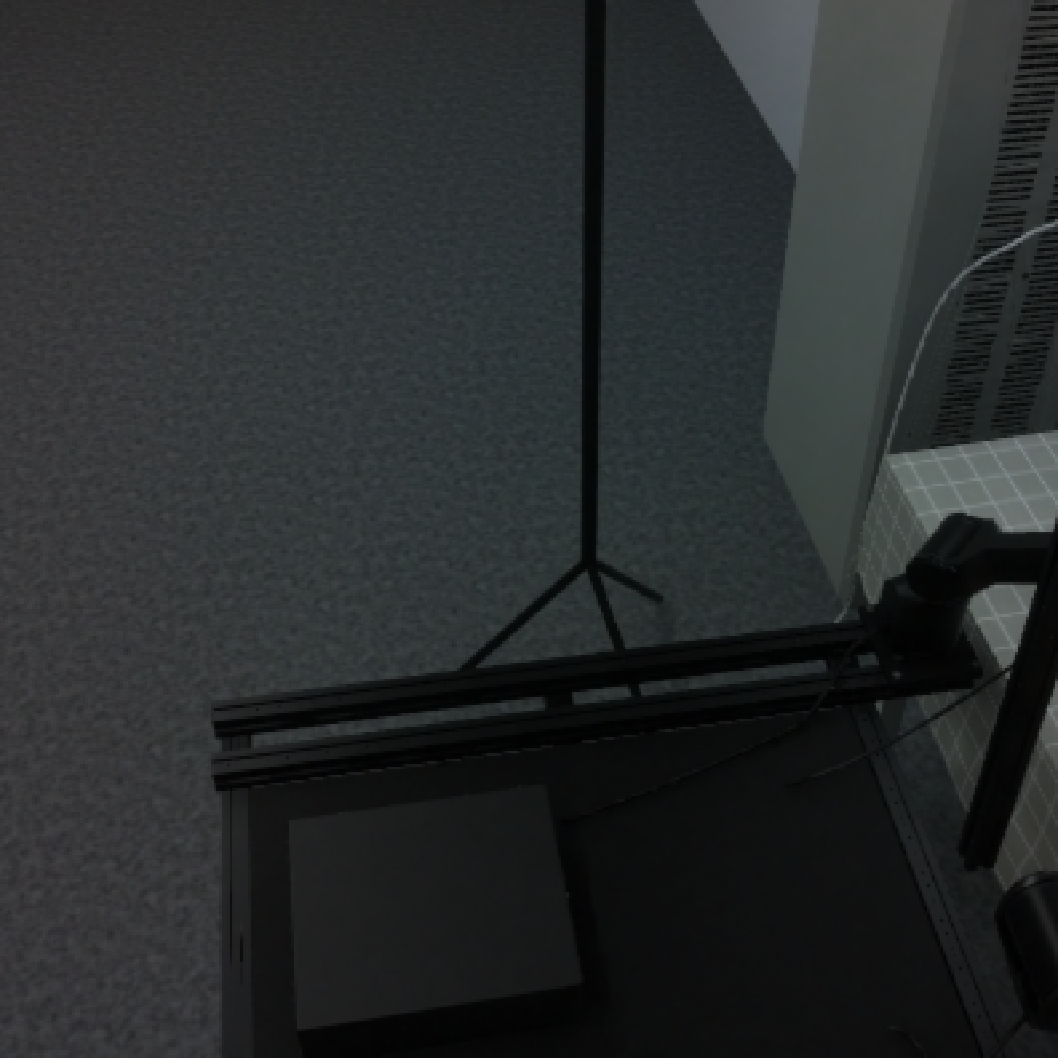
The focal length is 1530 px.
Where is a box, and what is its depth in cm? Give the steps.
Location: (428, 917)
Endpoints: (291, 943), (568, 904)
Apparent size = sqrt((568 - 291)**2 + (943 - 904)**2) = 280 px
Real size ~ 25.9 cm
Distance = focal length * real size / apparent size = 1530 * 25.9 / 280 = 141.5 cm
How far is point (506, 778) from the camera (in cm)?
164.4
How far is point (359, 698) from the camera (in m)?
1.687
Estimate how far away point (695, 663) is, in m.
1.752
